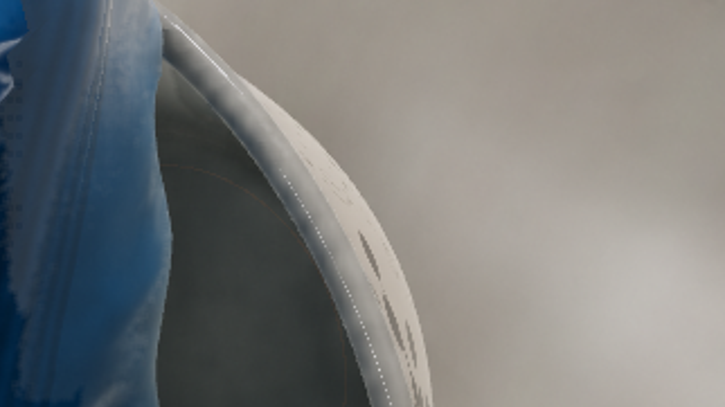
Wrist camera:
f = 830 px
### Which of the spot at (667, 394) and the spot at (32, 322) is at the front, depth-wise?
It's the spot at (32, 322).

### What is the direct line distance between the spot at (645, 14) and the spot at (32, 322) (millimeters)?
They're about 121 mm apart.

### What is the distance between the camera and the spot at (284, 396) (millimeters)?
Depth: 134 mm.

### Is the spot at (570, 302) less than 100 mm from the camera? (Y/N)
N

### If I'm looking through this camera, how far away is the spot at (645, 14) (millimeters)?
The spot at (645, 14) sits about 141 mm away.

